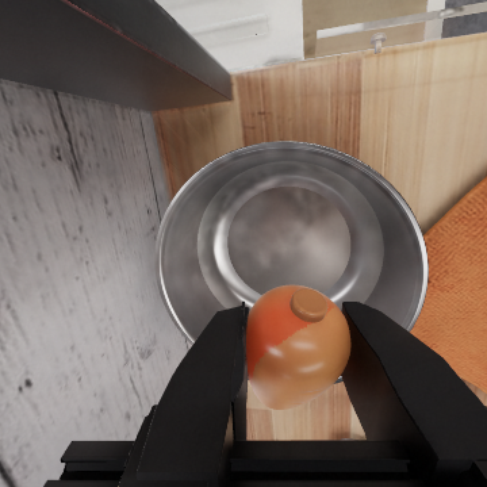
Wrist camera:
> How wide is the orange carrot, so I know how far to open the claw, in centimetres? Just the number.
2.9
